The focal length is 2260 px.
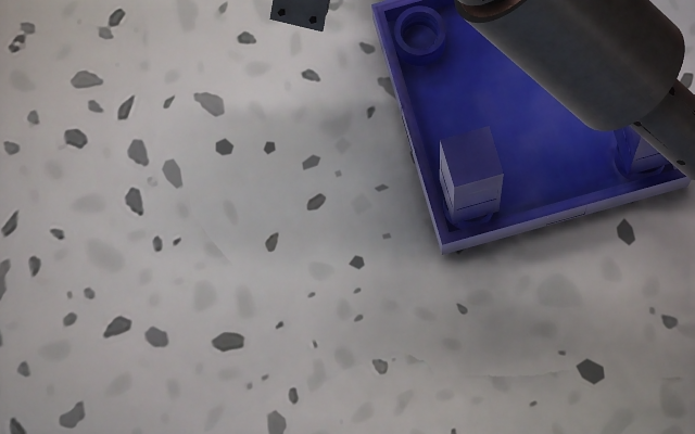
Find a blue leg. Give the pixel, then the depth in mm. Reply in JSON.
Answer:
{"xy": [465, 174], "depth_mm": 1310}

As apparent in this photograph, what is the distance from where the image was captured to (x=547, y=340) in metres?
1.420

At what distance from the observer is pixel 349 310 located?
4.688ft

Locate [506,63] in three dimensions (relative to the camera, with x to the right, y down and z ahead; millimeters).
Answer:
(102, -99, 1453)

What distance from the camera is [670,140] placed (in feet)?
3.341

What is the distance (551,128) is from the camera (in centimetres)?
144.3

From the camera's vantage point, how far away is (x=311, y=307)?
1430 mm

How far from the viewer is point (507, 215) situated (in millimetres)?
1432

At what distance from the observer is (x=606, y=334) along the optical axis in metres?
1.419

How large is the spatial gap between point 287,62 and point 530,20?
0.532 meters

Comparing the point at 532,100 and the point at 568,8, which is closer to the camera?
the point at 568,8

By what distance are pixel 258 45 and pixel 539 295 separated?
244mm

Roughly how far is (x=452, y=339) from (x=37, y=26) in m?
0.340

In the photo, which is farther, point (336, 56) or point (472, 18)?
point (336, 56)

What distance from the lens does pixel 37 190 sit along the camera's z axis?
1453mm

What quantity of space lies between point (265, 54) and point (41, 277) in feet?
0.667

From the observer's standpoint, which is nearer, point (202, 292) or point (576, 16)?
point (576, 16)

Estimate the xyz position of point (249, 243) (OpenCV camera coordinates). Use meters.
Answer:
(-0.063, 0.017, 1.441)
